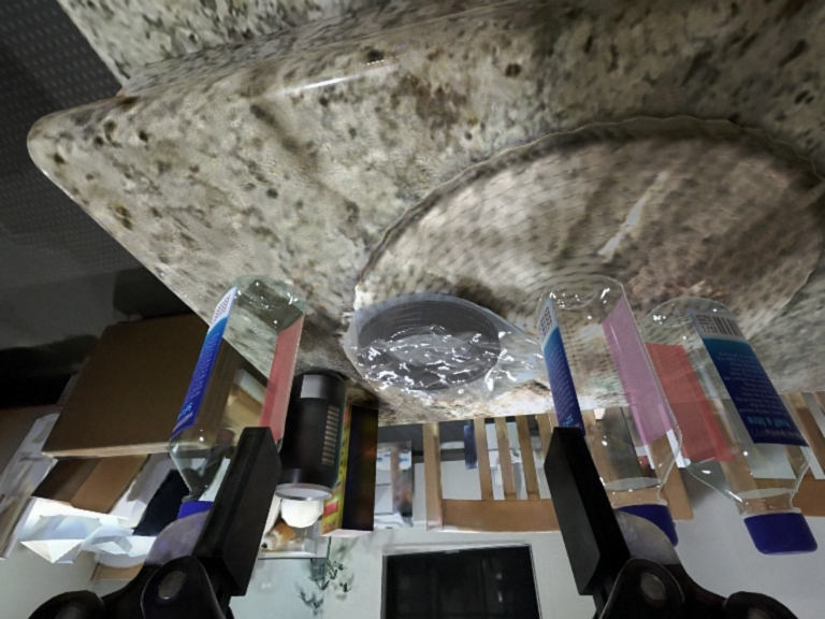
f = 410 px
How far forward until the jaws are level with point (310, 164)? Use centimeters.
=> about 15.1 cm
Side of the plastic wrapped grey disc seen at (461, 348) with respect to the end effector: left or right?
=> right
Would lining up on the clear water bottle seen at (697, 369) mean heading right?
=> yes
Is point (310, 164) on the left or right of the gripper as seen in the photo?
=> left
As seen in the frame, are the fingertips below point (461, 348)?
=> yes
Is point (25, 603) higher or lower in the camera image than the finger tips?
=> lower
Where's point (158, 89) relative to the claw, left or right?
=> left
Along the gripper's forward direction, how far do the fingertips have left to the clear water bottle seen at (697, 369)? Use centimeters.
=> about 12.4 cm
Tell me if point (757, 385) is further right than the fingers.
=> yes
